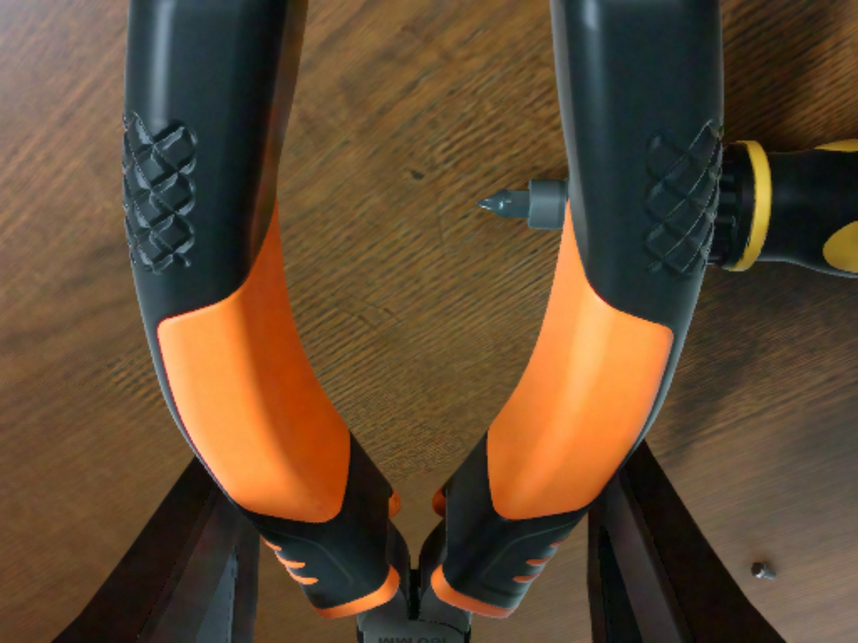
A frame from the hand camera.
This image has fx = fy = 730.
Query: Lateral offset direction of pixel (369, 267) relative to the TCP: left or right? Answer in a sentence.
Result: Aligning the TCP with pixel (369, 267) requires a shift to the left.
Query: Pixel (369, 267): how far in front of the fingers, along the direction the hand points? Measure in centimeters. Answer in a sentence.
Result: Counting only the direction the gripper points, pixel (369, 267) is ahead of the jaw tips by 8.6 centimeters.
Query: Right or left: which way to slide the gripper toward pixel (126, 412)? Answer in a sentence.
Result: To line up with pixel (126, 412), the gripper must shift left.
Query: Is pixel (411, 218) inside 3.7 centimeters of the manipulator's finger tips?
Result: no
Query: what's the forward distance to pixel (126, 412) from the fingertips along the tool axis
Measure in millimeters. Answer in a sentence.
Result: The remaining forward travel before the fingers are even with pixel (126, 412) is 86 millimeters.
